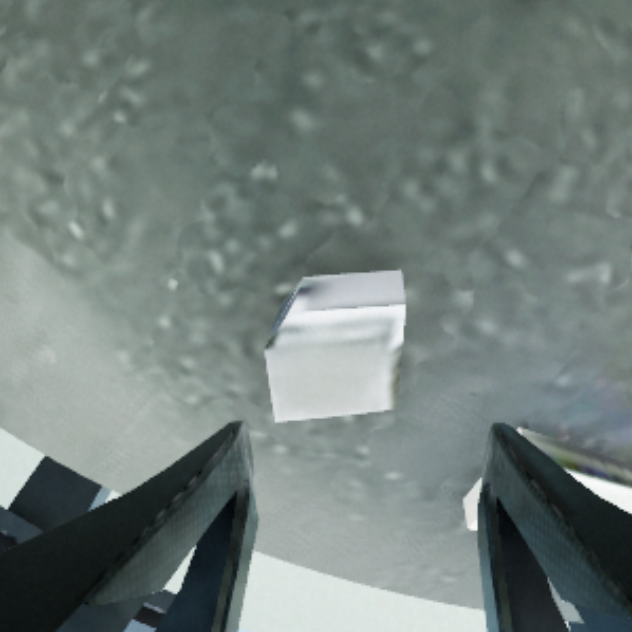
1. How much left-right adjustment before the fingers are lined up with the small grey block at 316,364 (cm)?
1.2 cm left.
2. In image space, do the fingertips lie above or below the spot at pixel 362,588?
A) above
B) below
A
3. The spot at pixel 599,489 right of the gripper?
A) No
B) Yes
B
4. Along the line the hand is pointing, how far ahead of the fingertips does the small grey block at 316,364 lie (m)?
0.024 m.
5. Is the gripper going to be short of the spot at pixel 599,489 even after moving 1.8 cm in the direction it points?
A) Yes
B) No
A
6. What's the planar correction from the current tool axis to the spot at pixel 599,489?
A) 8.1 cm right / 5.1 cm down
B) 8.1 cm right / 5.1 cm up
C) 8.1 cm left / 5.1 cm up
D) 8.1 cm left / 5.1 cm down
A
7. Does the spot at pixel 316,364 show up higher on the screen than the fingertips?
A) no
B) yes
B
